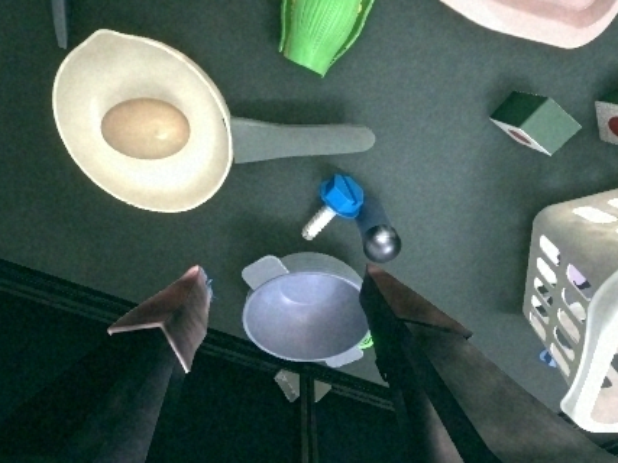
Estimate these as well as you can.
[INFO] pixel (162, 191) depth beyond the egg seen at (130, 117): 61 millimetres
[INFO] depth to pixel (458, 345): 63 millimetres
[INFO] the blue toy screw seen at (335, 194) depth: 219 millimetres
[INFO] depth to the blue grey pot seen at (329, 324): 315 millimetres
